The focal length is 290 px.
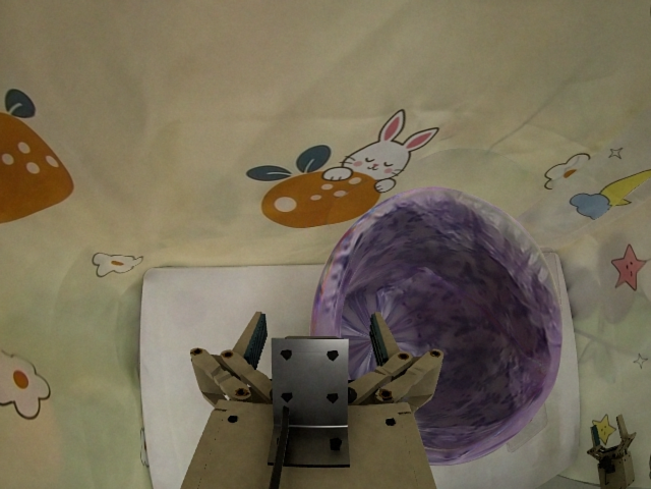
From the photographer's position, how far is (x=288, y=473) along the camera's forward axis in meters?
0.074

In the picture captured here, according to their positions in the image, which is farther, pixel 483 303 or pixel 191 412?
pixel 191 412

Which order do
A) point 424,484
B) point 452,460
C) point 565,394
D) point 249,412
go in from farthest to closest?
point 565,394, point 452,460, point 249,412, point 424,484

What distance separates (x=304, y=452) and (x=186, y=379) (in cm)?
45.5

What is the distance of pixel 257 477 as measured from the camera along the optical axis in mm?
71

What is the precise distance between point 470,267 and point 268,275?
1.116 feet

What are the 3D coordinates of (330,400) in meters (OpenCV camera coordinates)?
(0.002, 0.054, 0.092)

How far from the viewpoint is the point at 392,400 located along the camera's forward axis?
4.47 inches

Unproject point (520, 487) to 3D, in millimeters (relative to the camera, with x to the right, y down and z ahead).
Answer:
(449, 559, 399)

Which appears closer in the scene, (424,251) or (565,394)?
(424,251)

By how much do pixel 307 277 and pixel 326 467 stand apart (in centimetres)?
45.2

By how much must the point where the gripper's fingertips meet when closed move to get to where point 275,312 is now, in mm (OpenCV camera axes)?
(-83, 63, 277)

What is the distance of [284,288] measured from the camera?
51.5 cm

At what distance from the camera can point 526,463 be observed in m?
0.424

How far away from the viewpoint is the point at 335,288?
225mm

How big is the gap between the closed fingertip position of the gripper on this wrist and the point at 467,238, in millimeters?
193

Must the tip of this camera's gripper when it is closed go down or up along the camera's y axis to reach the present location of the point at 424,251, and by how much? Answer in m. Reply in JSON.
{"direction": "up", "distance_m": 0.047}

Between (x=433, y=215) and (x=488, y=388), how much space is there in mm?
206

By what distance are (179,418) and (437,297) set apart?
488 mm

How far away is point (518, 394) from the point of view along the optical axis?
22.4 centimetres

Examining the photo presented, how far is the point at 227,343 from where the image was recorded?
467 millimetres

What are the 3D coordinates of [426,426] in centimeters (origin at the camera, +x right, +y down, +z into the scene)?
(10.2, 18.2, 24.3)

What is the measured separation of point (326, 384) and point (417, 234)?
0.253 meters

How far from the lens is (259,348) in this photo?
7.19 inches

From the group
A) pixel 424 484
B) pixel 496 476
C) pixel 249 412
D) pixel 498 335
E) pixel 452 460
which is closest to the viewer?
pixel 424 484

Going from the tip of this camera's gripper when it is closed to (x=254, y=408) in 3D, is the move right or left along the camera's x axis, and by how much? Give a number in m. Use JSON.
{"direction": "left", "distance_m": 0.023}

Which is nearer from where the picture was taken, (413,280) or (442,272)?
(442,272)
